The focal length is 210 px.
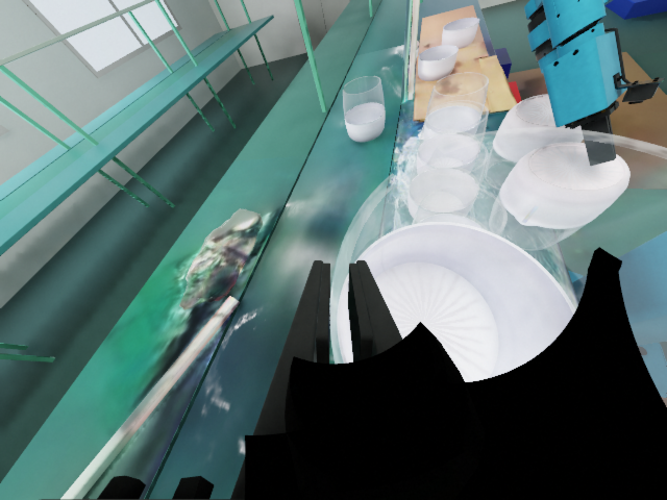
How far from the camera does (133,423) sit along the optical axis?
0.458 metres

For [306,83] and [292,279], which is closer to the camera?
[292,279]

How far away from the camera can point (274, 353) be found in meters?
0.498

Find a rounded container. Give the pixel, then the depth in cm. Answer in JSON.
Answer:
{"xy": [367, 93], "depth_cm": 71.9}

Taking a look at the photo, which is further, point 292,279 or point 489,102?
point 489,102

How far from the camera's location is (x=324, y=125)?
1.021 m

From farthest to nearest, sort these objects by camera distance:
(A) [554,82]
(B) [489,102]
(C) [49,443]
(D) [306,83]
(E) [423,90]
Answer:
(D) [306,83] → (E) [423,90] → (B) [489,102] → (C) [49,443] → (A) [554,82]

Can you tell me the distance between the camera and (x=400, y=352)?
0.052ft

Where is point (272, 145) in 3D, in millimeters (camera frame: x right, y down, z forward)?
(-302, -518, 1024)

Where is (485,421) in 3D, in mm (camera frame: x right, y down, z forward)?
(9, 11, 13)

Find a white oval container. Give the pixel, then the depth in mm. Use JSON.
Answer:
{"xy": [439, 66], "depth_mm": 910}

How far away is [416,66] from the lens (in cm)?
109.3

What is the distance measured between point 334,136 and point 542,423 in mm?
1072

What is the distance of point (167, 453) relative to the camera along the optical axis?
0.439 metres

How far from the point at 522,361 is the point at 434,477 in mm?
238

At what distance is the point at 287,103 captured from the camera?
1.253 metres

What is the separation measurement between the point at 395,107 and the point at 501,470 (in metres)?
1.189

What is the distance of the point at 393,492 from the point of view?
0.038 feet

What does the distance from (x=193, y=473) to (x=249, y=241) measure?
546 mm
